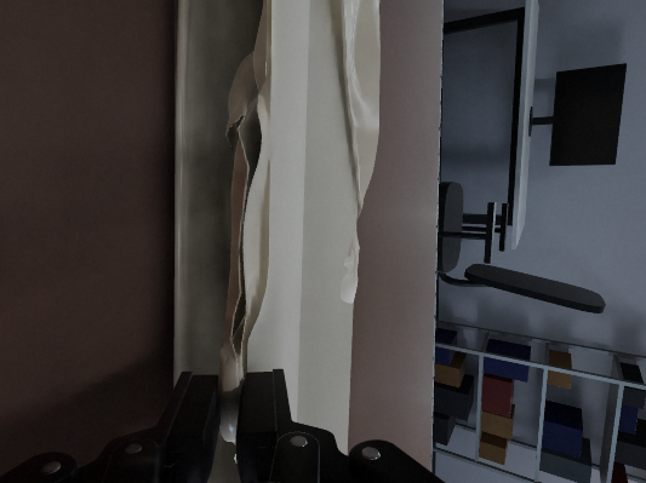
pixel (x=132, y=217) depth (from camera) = 18 centimeters.
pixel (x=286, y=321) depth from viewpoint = 23 centimeters.
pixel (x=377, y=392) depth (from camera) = 49 centimeters.
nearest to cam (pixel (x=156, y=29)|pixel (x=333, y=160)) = Pixel (x=156, y=29).
